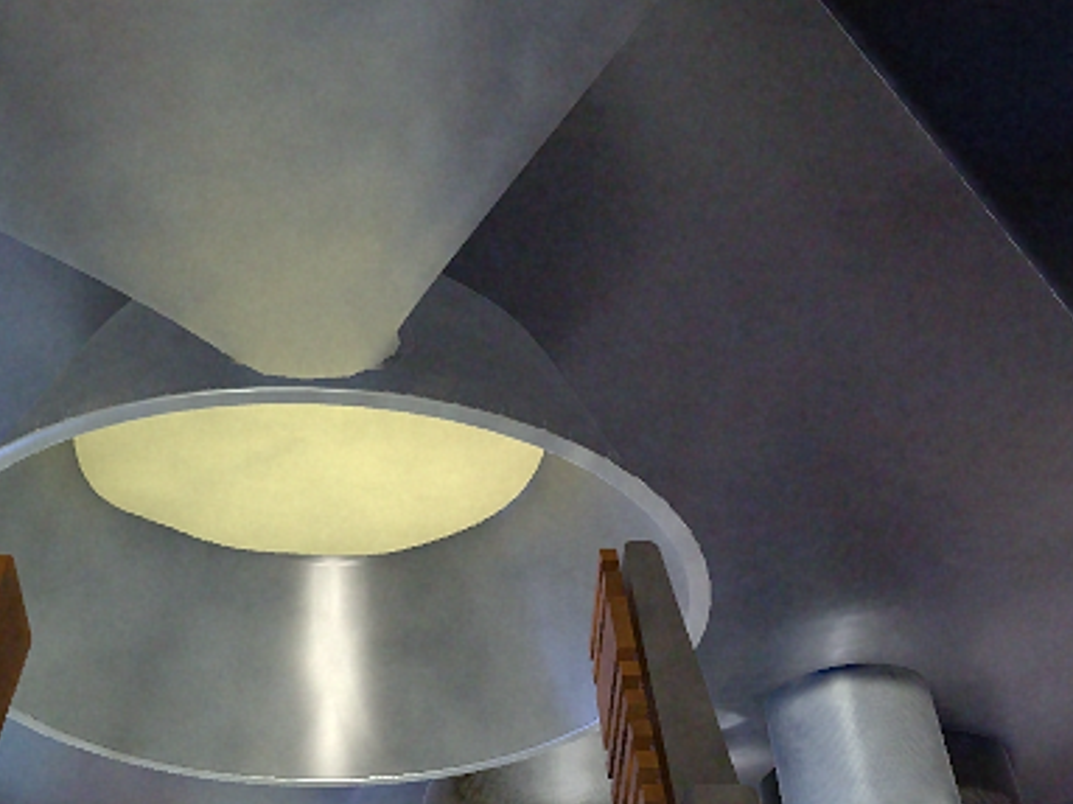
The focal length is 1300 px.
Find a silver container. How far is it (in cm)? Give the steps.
Position in the image: (889, 718)
Endpoints: (776, 766), (941, 735)
Span in the image = √((941 - 776)² + (766 - 735)²) = 168 px
True span ≈ 5.8 cm
Distance = focal length × true span / span in the image = 1300 × 5.8 / 168 = 44.9 cm
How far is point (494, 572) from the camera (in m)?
0.362
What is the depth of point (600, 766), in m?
0.485
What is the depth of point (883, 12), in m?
0.243
